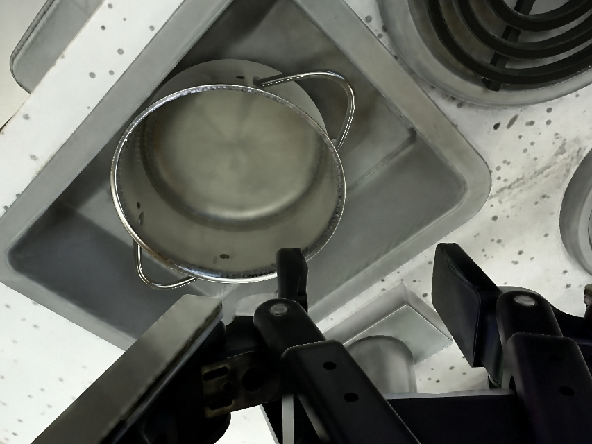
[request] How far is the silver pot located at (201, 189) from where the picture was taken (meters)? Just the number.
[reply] 0.359
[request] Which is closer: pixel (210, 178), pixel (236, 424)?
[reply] pixel (210, 178)
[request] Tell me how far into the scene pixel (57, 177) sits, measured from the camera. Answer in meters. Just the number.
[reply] 0.273
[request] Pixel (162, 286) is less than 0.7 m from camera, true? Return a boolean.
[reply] True
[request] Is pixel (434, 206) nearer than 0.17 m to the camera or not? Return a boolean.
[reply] False
